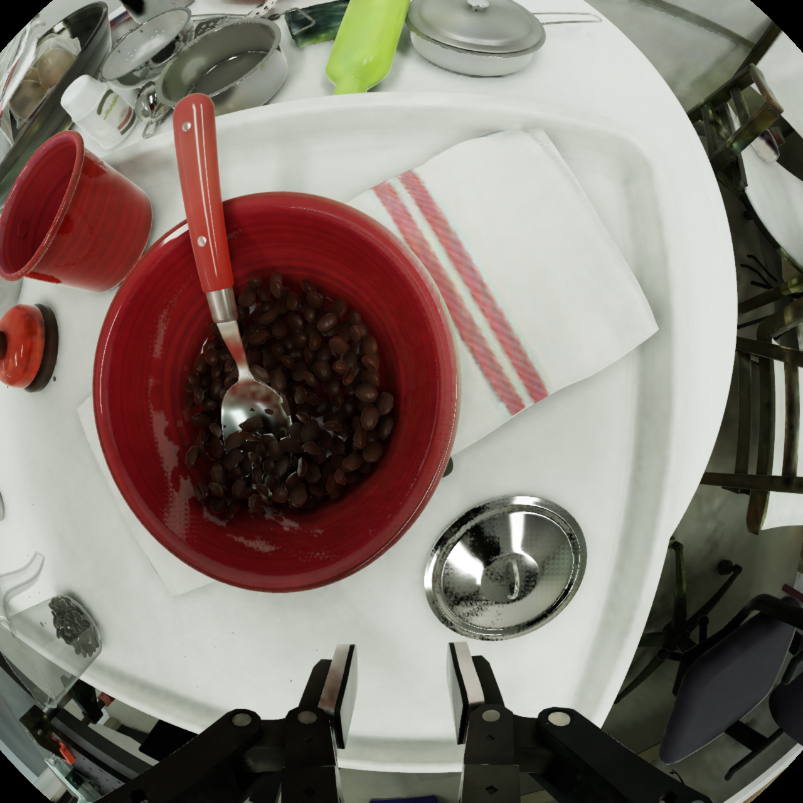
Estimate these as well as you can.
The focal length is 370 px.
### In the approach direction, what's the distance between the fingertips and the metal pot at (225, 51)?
5.0 centimetres

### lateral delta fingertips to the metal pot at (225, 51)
left 13.8 centimetres

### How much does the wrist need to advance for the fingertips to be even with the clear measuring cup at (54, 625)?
3.7 centimetres

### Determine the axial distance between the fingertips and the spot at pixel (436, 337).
0.9 centimetres

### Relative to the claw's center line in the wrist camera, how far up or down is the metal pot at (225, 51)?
up 37.4 centimetres

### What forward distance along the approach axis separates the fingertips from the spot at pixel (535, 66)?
5.9 centimetres

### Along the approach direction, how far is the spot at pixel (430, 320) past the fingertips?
0.9 centimetres

